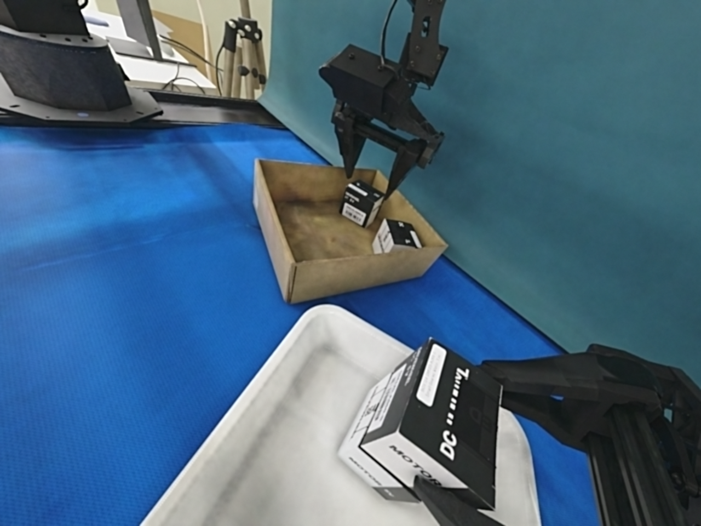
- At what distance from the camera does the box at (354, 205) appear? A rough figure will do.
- 0.39 meters
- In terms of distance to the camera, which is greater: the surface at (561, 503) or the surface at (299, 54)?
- The surface at (299, 54)
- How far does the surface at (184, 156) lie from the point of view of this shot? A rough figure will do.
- 0.41 meters
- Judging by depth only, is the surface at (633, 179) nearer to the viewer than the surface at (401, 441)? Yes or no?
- No
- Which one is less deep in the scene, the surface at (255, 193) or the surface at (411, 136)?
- The surface at (255, 193)
